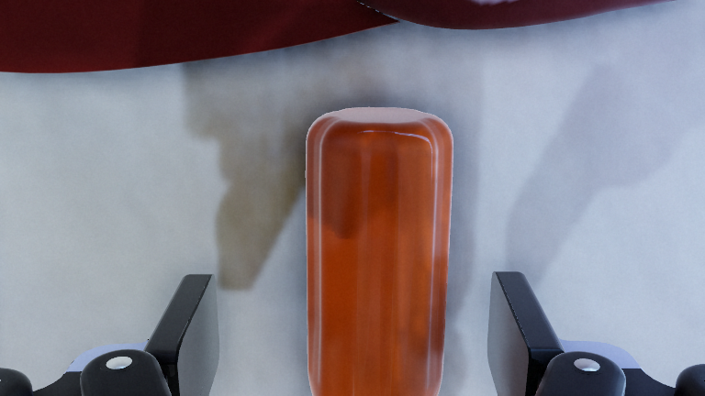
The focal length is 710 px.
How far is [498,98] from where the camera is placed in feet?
0.509

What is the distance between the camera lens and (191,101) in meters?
0.156

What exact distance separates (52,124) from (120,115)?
15mm

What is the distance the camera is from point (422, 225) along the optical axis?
135 millimetres

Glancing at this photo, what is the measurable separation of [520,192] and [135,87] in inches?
3.47

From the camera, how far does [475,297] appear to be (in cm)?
16.9

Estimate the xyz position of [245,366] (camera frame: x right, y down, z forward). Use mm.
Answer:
(-26, 41, 175)

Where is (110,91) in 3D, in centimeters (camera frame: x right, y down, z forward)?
(-5.3, -2.3, 15.5)

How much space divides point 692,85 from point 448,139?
5.9 centimetres

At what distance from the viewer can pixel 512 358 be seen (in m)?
0.132

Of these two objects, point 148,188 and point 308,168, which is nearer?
point 308,168

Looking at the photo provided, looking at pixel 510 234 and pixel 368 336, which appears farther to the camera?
pixel 510 234

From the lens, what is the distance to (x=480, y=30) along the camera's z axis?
0.495 feet

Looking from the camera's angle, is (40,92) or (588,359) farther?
(40,92)

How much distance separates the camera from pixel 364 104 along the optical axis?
15.6 centimetres

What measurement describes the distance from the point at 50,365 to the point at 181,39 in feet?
0.298

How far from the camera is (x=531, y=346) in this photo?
0.121 metres

